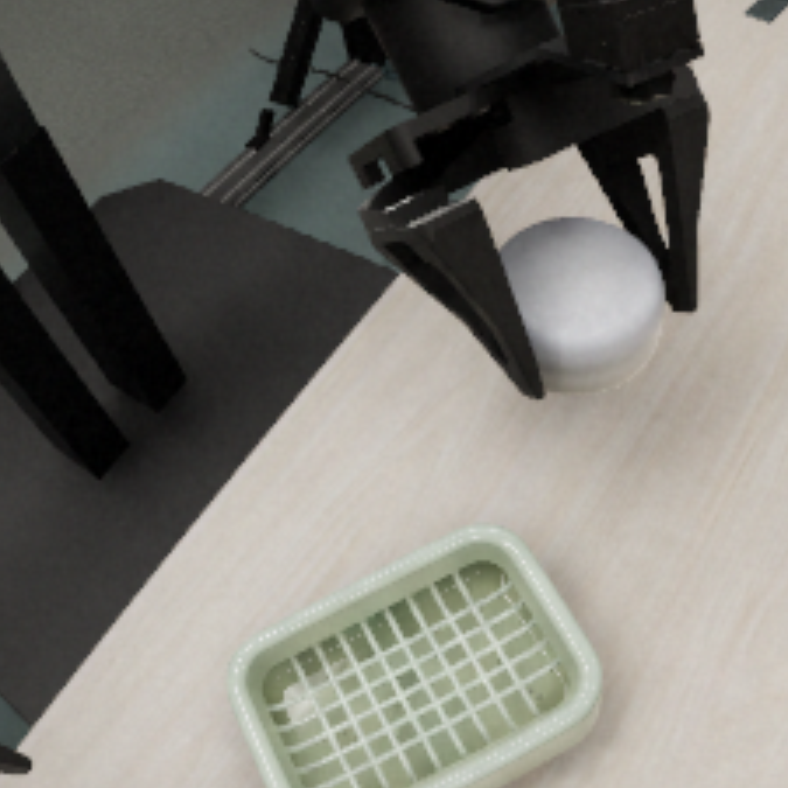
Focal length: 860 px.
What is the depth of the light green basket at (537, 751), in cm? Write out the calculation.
True size ≈ 12.1 cm
Opposite edges: (259, 772), (570, 609)
Size in pixels = √((570 − 259)² + (772 − 609)²) = 351 px
Depth = focal length × true size ÷ size in pixels = 860 × 12.1 ÷ 351 = 29.6 cm
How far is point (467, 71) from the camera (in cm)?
24.3
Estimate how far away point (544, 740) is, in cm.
26.8
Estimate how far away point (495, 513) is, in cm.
35.0
